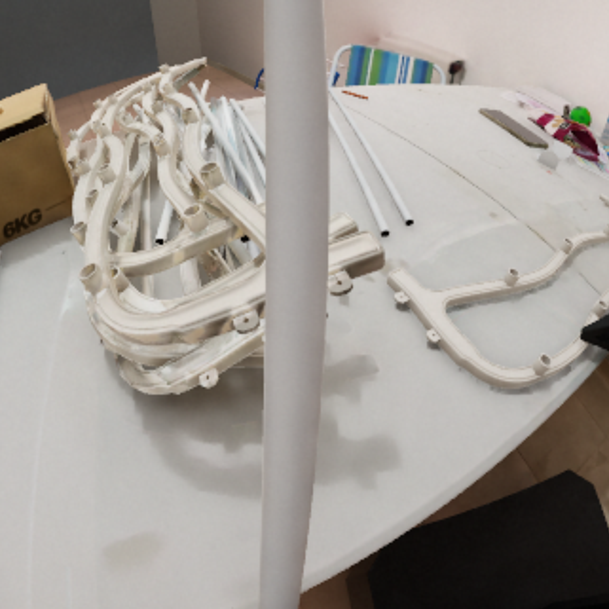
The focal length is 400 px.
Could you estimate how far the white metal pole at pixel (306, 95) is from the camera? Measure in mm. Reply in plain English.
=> Close to 58 millimetres.
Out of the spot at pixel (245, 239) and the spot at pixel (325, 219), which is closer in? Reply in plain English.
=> It's the spot at pixel (325, 219).
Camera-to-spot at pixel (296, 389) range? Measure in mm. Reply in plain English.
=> Around 66 millimetres.
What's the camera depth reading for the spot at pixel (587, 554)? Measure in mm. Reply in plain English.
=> It's 604 millimetres away.
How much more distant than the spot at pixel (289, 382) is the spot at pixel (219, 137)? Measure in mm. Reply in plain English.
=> by 441 millimetres
